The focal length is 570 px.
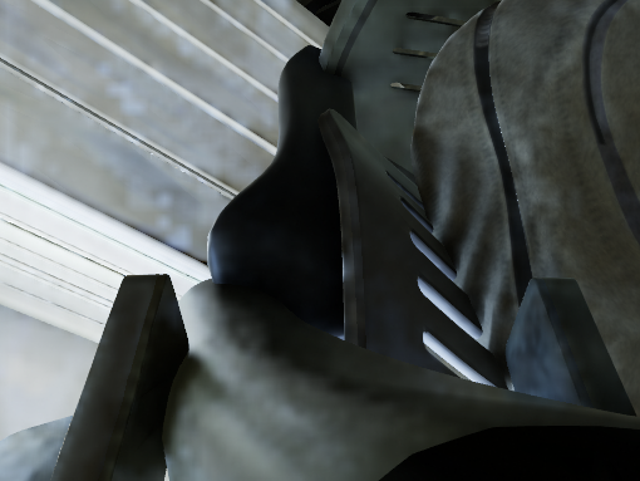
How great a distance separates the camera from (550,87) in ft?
0.806

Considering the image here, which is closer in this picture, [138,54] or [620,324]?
[620,324]

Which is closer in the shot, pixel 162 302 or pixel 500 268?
pixel 162 302

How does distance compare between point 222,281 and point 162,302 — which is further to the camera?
point 222,281

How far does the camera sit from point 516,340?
9.8cm

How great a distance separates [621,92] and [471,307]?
118mm

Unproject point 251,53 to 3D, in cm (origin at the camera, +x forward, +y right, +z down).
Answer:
(51.1, -6.2, -16.9)

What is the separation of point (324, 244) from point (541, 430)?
0.158 meters

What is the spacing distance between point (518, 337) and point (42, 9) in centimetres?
37.5

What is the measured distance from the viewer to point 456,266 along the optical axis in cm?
28.7

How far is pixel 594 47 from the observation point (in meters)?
0.244

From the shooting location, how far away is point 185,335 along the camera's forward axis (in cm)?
10.1

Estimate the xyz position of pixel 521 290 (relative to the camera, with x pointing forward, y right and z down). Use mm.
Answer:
(249, 89, 22)

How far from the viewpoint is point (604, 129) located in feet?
0.828

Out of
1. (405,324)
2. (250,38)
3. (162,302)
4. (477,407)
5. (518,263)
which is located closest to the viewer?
(477,407)

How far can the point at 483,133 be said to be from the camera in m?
0.271

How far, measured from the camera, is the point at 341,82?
1.223ft

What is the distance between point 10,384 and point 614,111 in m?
0.366

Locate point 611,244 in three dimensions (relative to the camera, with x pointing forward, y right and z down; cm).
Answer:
(24.6, 12.7, 0.2)

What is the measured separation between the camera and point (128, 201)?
315 mm

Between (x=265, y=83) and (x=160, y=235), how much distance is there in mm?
229

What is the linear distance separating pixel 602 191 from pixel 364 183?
107 mm

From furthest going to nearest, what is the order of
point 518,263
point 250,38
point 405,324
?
point 250,38 → point 518,263 → point 405,324
